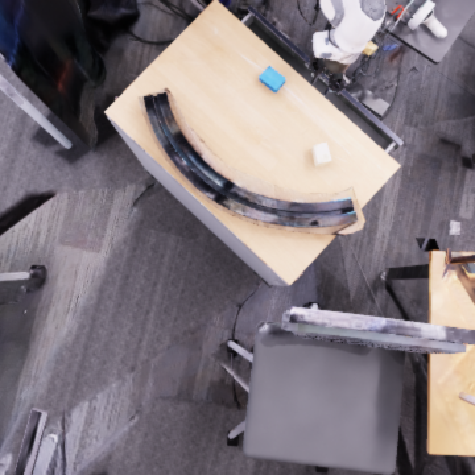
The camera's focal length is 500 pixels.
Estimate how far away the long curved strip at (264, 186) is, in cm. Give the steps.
Physical size ≈ 61.4 cm
Edge pixels: (146, 123), (351, 233)
Apparent size = √((351 − 146)² + (233 − 123)²) = 233 px
Distance from the camera = focal length × physical size ÷ apparent size = 500 × 61.4 ÷ 233 = 131.8 cm
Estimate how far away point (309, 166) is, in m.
1.40
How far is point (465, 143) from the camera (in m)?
2.31
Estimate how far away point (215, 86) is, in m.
1.42
